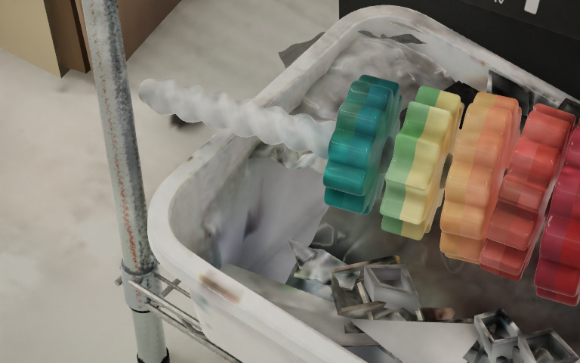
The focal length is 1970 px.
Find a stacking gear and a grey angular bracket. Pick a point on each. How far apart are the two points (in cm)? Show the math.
Stacking gear: at (430, 114), depth ≈ 140.0 cm
Grey angular bracket: at (402, 293), depth ≈ 139.0 cm
Difference in the image plane ≈ 12.7 cm
Depth difference = 140.0 - 139.0 = 1.0 cm
Straight-line distance = √(difference in the image plane² + depth difference²) = √(12.7² + 1.0²) = 12.7 cm
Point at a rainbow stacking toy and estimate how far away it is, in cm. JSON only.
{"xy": [220, 113], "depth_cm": 145.6}
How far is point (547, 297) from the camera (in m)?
1.416
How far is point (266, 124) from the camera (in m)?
1.450
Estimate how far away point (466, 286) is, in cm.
148.6
